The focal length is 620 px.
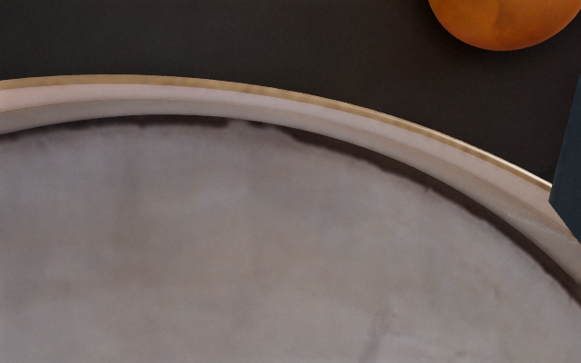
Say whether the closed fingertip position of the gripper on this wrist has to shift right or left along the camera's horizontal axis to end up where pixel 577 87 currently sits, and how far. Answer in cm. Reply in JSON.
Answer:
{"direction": "right", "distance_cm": 3.9}

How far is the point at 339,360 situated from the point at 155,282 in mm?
57

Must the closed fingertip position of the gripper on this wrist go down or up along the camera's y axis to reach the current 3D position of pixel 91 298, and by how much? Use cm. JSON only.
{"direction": "down", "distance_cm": 3.7}

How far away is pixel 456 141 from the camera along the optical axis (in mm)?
112

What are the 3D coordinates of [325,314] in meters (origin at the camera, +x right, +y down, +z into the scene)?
(0.010, 0.038, 0.178)

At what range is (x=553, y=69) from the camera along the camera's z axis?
0.198m

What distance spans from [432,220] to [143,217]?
0.081m

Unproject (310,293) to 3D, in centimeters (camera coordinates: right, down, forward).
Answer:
(0.6, 3.2, 17.7)

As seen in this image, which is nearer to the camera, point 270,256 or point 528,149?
point 270,256

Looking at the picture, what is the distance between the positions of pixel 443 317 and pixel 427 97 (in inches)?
2.62

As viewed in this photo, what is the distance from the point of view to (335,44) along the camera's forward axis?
0.189 meters

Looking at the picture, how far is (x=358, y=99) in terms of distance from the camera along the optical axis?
19.1 cm

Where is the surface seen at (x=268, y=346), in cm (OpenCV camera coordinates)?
(-0.6, 4.7, 17.7)

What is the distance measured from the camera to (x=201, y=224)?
172mm

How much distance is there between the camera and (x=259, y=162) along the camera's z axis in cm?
17.2

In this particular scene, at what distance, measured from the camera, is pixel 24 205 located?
6.53 inches

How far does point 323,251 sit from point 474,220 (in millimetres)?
45

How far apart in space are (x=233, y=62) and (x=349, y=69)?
0.035 metres

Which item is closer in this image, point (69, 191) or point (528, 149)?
point (69, 191)

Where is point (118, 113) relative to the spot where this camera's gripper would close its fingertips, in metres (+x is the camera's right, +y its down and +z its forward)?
(-0.041, -0.012, 0.081)

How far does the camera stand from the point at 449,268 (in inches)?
7.13

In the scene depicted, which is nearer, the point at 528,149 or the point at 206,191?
the point at 206,191

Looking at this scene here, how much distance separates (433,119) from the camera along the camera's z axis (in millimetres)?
194

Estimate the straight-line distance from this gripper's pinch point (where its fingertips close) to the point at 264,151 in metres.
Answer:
0.092
